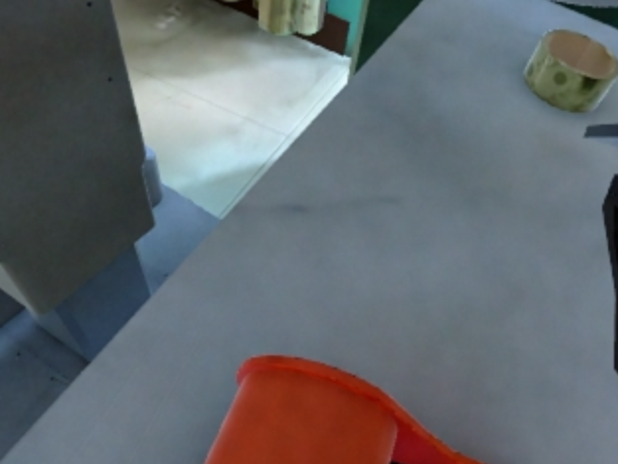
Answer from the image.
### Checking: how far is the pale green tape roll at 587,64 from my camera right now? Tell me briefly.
Estimated at 0.472 meters.

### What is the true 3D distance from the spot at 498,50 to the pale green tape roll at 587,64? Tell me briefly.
Estimated: 0.102 meters.

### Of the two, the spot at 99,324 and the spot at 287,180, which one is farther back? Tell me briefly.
The spot at 99,324 is further.

